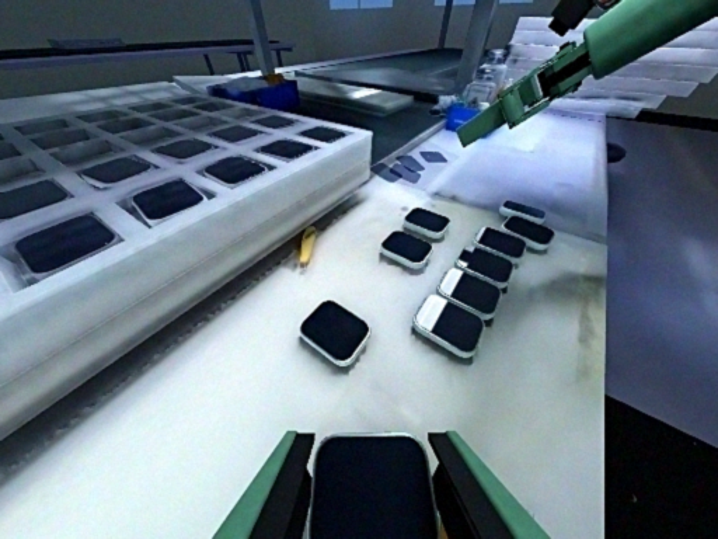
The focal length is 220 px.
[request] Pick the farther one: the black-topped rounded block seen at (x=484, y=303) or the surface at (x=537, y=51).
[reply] the surface at (x=537, y=51)
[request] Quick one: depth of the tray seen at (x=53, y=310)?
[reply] 10.4 cm
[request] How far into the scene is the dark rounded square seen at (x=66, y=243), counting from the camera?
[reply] 12.1 cm
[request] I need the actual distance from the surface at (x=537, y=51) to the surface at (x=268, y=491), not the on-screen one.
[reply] 97.7 cm
